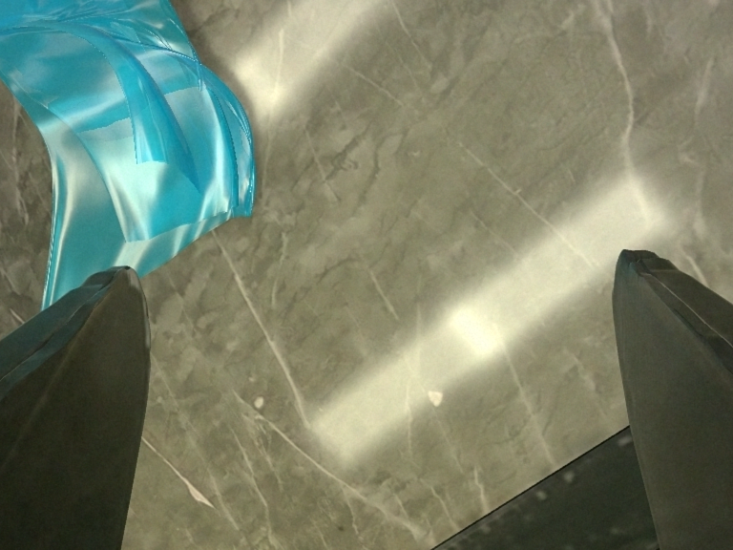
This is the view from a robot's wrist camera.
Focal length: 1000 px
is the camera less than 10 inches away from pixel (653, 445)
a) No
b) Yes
b)
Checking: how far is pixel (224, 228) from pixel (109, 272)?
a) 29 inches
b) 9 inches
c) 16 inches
c)
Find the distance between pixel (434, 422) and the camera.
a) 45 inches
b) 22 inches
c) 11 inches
b)
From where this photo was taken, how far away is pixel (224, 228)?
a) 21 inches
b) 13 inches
a)
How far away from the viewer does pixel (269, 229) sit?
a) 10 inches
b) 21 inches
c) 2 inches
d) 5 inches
b)
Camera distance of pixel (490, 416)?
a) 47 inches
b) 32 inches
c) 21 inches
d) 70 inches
c)
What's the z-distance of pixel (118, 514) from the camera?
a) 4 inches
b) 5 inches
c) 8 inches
b)
